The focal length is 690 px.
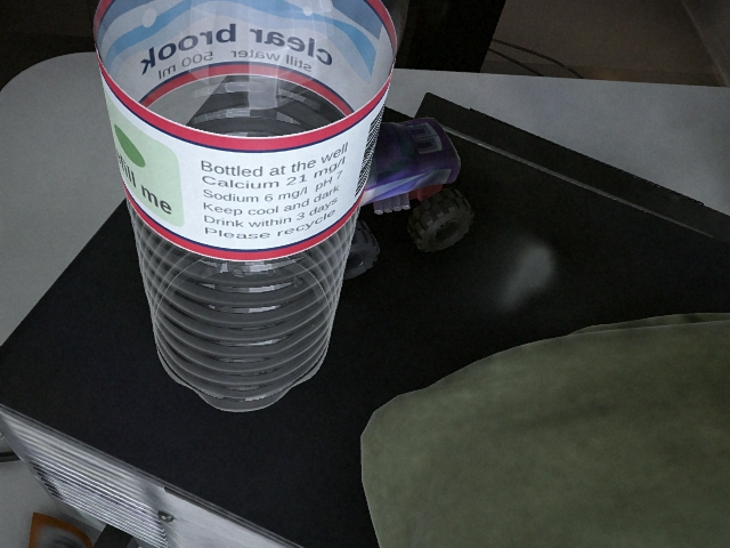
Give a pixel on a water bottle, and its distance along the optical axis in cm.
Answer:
(238, 255), 15.9 cm

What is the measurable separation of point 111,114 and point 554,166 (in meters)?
0.46

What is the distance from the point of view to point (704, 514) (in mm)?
131

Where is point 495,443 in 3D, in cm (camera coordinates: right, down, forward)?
(3.0, 3.9, 16.1)

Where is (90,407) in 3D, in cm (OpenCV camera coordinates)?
(-9.3, 4.5, 23.5)

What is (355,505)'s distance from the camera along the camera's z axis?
0.23 m

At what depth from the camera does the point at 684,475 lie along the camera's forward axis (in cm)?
13.8

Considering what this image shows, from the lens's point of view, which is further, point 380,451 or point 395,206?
point 395,206

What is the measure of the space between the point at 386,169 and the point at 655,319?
4.51 inches

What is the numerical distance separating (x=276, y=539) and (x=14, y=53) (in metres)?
1.66

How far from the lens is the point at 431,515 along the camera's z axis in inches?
6.34

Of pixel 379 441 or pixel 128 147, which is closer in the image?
pixel 128 147

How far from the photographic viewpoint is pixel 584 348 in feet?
0.57

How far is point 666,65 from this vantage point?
1.99 metres

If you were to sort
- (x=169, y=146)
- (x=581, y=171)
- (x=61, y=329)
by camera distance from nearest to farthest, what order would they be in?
(x=169, y=146), (x=61, y=329), (x=581, y=171)

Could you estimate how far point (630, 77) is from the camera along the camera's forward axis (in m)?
1.93

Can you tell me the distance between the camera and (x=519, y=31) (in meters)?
1.95

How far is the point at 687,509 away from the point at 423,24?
893 millimetres

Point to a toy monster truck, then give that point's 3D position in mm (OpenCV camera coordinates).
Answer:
(429, 158), at (24, -44, 263)
